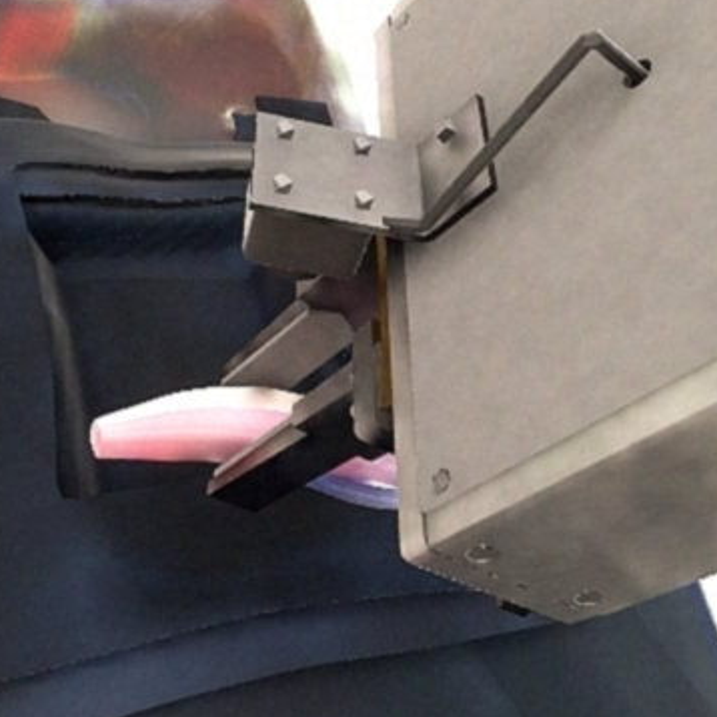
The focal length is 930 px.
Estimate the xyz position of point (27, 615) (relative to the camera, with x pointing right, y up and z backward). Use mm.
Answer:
(-96, -74, -265)

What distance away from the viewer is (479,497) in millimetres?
143

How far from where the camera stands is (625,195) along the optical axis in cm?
14.5

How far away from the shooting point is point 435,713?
0.981ft

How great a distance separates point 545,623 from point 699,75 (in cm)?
25.5

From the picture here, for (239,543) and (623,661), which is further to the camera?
(623,661)

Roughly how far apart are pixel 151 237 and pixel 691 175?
30.6cm

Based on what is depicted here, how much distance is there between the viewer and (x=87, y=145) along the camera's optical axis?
0.419m

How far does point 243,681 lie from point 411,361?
0.143 meters

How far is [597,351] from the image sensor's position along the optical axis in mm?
137

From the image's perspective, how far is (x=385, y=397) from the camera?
0.181 metres

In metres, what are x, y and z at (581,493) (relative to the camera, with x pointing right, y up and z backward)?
(0.032, -0.019, -0.135)

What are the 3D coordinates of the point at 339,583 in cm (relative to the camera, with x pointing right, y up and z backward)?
(-0.6, -7.2, -29.9)

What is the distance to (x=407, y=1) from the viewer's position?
0.234 metres

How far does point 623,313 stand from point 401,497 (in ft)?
0.158

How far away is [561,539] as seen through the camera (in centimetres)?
14.7

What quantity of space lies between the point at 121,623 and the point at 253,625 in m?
0.040

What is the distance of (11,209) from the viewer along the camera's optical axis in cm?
36.2

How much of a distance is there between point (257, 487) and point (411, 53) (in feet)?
0.374
